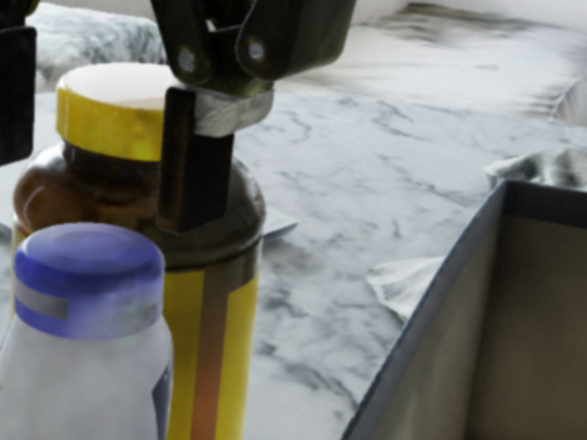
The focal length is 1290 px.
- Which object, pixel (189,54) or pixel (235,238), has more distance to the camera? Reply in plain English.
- Pixel (235,238), I'd say.
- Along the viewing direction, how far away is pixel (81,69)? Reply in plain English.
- Maybe 41.1 cm.
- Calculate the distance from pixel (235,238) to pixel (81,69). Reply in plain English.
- I get 7.5 cm.
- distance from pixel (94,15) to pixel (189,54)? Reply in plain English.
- About 139.5 cm.
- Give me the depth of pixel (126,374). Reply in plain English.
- Around 33.2 cm.
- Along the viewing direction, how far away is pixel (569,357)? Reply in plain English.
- The depth is 50.8 cm.
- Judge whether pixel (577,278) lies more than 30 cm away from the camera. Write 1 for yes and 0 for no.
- 1
